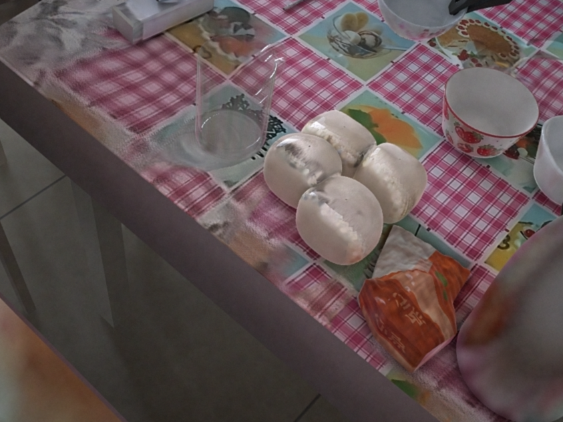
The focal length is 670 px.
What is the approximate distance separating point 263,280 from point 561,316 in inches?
11.68

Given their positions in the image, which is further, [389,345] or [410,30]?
[410,30]

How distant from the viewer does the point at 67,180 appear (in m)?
1.627

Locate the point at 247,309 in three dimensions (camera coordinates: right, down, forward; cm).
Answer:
(-3.9, 11.2, 76.2)

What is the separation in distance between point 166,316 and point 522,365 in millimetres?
1007

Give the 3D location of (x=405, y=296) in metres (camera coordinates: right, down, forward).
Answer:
(0.118, 0.082, 0.645)

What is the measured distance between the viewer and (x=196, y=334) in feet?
4.714

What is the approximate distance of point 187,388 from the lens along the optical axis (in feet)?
4.478

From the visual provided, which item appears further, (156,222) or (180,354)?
(180,354)

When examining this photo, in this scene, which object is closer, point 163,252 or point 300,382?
point 163,252

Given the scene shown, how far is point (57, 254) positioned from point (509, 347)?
1174mm

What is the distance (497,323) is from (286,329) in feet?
0.784

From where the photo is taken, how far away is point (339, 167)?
2.305 feet

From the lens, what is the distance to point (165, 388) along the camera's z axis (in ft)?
4.463

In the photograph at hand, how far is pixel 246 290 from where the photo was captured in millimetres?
735

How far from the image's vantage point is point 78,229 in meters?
1.551

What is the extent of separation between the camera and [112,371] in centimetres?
136.7
